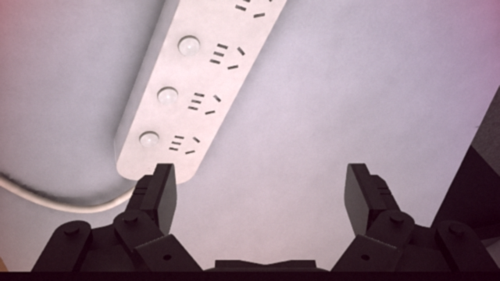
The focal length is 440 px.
Input: In the direction the gripper is pointing, how far off is the white power cord (meters)?
Output: roughly 0.149 metres
Input: Checking: how far is the spot at pixel (233, 252) from my camera right now (meters)?
Output: roughly 0.530 metres
Input: Would the spot at pixel (26, 236) remain out ahead of the end effector after it moves 0.07 metres forward? Return a boolean.
Output: true
